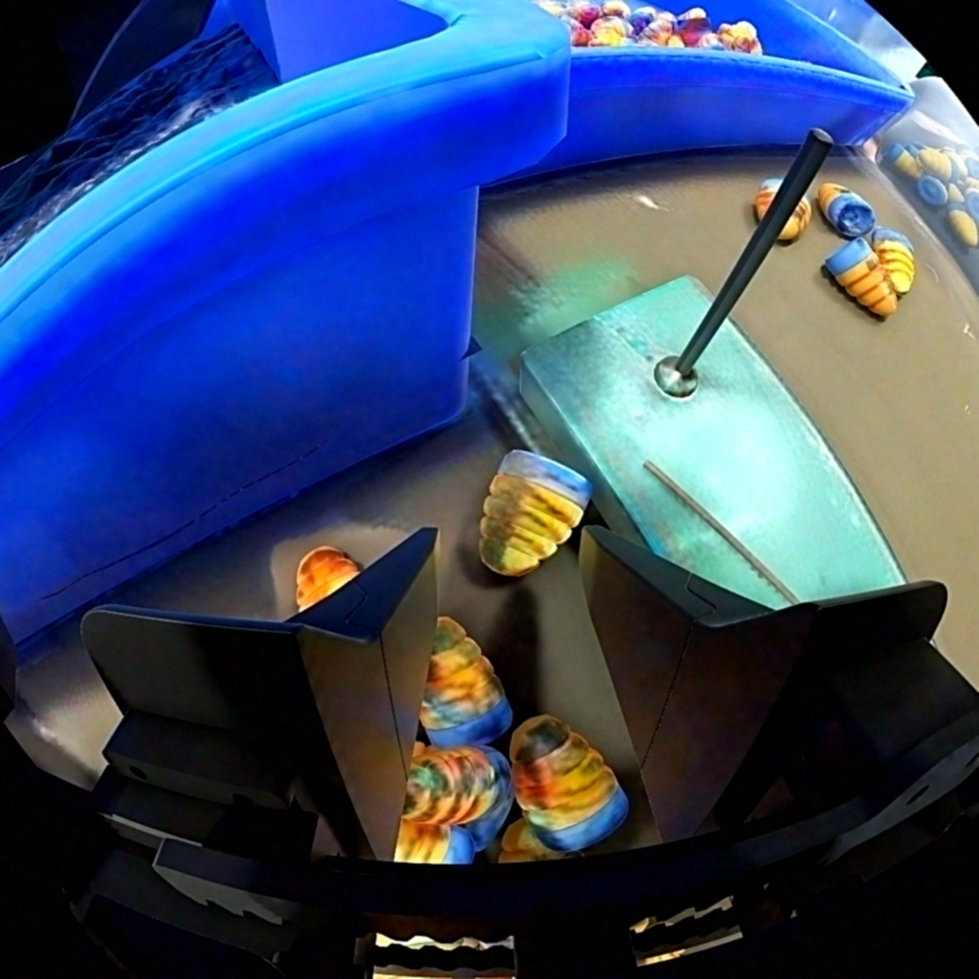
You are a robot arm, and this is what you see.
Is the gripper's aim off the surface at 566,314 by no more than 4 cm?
no

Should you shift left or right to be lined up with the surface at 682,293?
From what I can see, right.

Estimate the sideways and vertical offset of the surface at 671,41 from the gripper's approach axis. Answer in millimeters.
The gripper should go 135 mm right and 275 mm up.

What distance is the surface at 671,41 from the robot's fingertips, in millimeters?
Roughly 375 mm.

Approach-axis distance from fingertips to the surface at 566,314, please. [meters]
Around 0.075 m to go.

